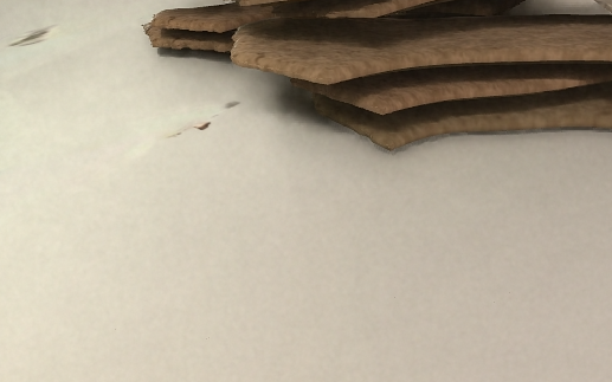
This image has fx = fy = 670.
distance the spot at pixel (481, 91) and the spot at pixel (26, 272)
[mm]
265 millimetres
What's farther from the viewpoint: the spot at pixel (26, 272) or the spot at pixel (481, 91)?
The spot at pixel (481, 91)
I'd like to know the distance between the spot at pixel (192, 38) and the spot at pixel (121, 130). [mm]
122 millimetres
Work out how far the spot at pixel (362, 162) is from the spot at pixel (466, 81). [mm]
82 millimetres
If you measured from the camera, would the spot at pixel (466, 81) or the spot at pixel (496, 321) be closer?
The spot at pixel (496, 321)
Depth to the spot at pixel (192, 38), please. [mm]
538 millimetres
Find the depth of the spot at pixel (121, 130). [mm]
454 millimetres
